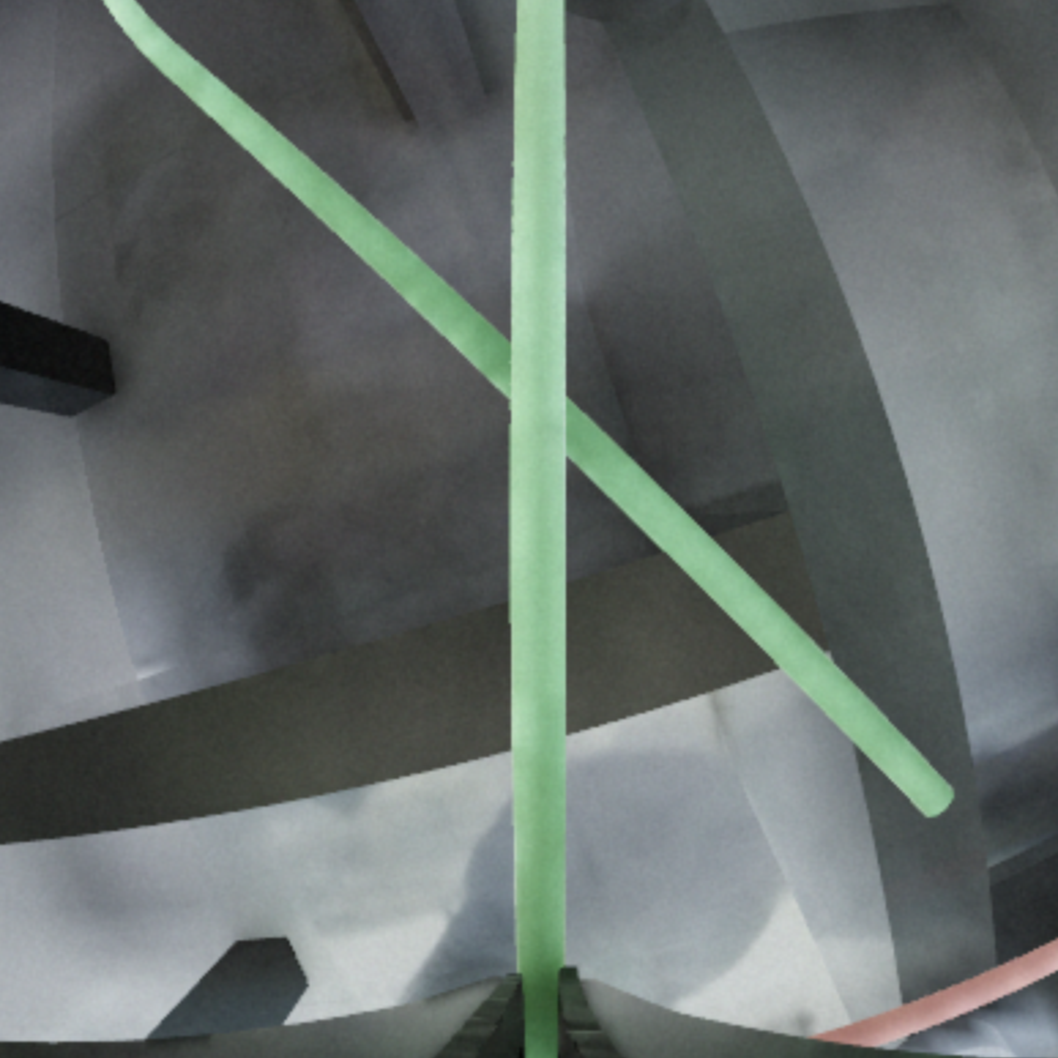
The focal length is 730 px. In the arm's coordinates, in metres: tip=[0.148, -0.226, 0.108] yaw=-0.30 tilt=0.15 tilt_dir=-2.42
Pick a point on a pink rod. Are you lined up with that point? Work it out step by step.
Pink rod: at (941, 1007)
Going straight down, the gripper lands at: (555, 929)
Gap right in the picture ≈ 0.068 m
Gap up in the picture ≈ -0.020 m
Picture right, in the arm's axes = (cos(yaw), sin(yaw)) = (cos(-0.30), sin(-0.30)) = (0.955, -0.296)
Picture up, in the arm's axes = (-sin(yaw), cos(yaw)) = (0.296, 0.955)
Move = gap right × picture right + gap up × picture up = 0.068 × (0.955, -0.296) + (-0.020) × (0.296, 0.955) = (0.059, -0.039) m
Goal = tip + move = (0.148, -0.226) + (0.059, -0.039) = (0.207, -0.265) m
Distance to move = √(0.059² + (-0.039)²) = 0.071 m
Lined up (within 0.02 m)? 0.071 ≥ 0.02, so no
